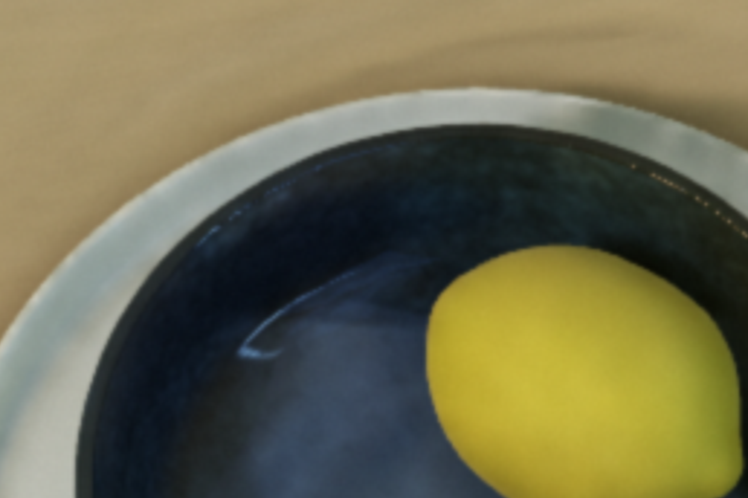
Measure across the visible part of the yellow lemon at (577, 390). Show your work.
Real size ≈ 7.3 cm
Edge pixels: (432, 390), (739, 390)
Size in pixels = 739 − 432 = 307 px
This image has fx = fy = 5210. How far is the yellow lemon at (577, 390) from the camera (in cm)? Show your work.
Depth = focal length × real size ÷ size in pixels = 5210 × 7.3 ÷ 307 = 123.9 cm
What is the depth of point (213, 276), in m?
1.24
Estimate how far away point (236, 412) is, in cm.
126.5
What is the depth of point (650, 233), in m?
1.26
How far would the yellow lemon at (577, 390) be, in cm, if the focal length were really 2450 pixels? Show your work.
Depth = focal length × real size ÷ size in pixels = 2450 × 7.3 ÷ 307 = 58.3 cm
